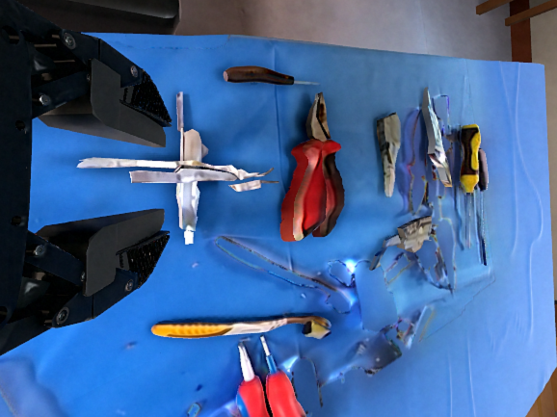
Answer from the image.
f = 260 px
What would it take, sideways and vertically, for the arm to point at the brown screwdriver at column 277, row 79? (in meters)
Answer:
0.081m right; 0.099m up
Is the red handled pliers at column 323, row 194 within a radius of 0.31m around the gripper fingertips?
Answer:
yes
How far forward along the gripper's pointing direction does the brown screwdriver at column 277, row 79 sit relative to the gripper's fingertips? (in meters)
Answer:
0.074m
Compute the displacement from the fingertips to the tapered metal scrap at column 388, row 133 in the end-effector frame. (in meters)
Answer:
0.223m right; 0.061m up; 0.175m forward
